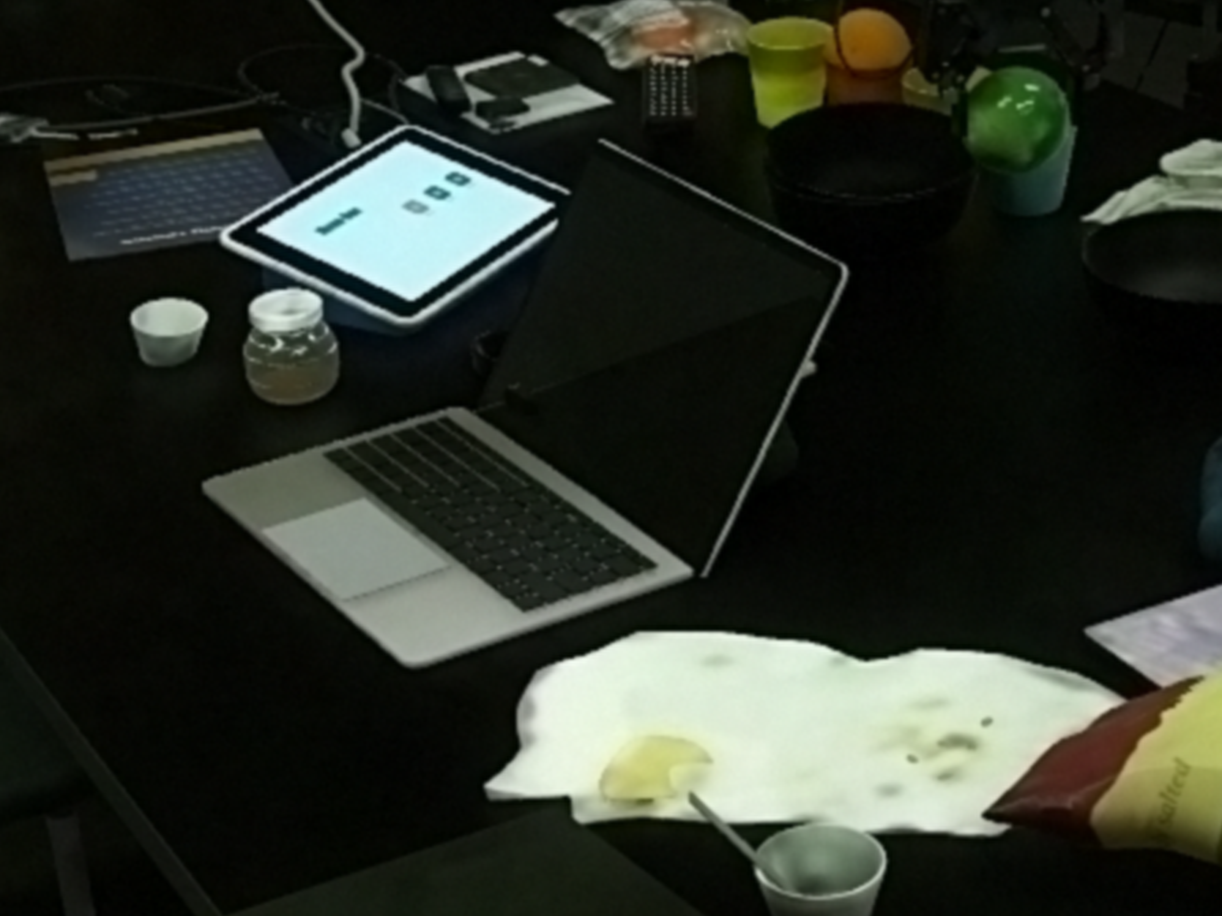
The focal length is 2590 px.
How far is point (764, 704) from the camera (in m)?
1.514
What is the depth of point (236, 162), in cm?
236.9
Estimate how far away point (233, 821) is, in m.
1.457
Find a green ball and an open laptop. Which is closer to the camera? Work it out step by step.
Green ball: at (1026, 135), depth ≈ 190.5 cm
Open laptop: at (676, 386), depth ≈ 170.0 cm
Depths: 170.0 < 190.5
Closer to the camera: open laptop
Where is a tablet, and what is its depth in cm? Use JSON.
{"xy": [425, 239], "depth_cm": 207.7}
